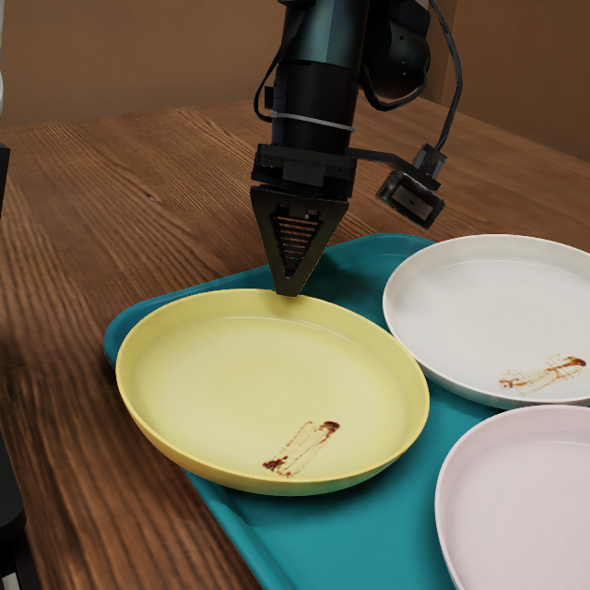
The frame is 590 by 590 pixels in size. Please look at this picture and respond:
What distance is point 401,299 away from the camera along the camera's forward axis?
18.83 inches

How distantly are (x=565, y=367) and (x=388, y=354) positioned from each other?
0.384 feet

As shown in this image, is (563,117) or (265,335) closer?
(265,335)

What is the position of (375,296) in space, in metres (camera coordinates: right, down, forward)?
(0.064, 0.001, 0.496)

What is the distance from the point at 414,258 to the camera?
1.619ft

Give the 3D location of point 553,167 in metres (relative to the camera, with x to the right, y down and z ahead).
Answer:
(0.326, -0.161, 0.782)

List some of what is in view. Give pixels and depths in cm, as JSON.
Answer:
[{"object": "yellow plate", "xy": [247, 387], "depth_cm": 37.8}]

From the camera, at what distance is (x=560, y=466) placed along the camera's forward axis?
350 mm

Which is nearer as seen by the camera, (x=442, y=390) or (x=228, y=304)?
(x=442, y=390)

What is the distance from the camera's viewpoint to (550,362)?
41.6 centimetres

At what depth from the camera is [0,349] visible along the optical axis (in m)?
0.420

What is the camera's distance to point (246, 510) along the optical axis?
31.8cm

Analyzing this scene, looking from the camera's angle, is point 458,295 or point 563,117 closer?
point 458,295

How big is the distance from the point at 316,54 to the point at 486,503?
0.941 feet

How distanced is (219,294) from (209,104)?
57.3 cm

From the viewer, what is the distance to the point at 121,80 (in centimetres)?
84.6

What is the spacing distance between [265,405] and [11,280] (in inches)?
10.03

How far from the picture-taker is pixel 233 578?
290 mm
